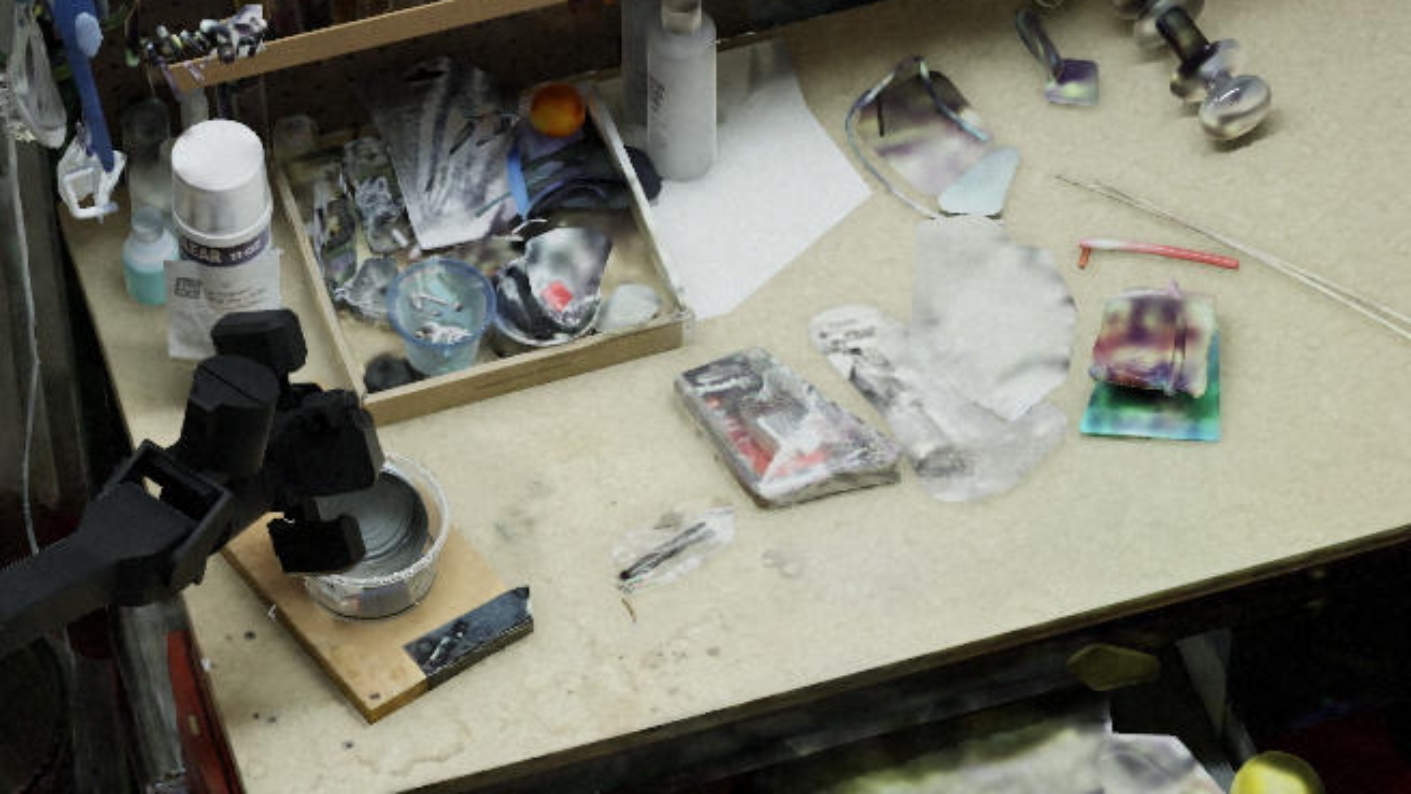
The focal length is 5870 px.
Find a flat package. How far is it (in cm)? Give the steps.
Position in the image: (775, 442)
Edges: (682, 372), (847, 489)
Span in pixels = √((847 - 682)² + (489 - 372)²) = 202 px
True span ≈ 15.1 cm
Distance = focal length × true span / span in pixels = 5870 × 15.1 / 202 = 438.8 cm
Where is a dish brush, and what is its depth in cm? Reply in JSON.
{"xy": [20, 74], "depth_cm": 407.4}
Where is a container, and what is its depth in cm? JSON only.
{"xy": [536, 289], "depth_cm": 426.6}
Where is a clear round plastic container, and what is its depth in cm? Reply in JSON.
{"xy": [345, 599], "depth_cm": 407.3}
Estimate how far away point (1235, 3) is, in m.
4.483
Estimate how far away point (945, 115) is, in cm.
441.1
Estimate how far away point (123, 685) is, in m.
4.820
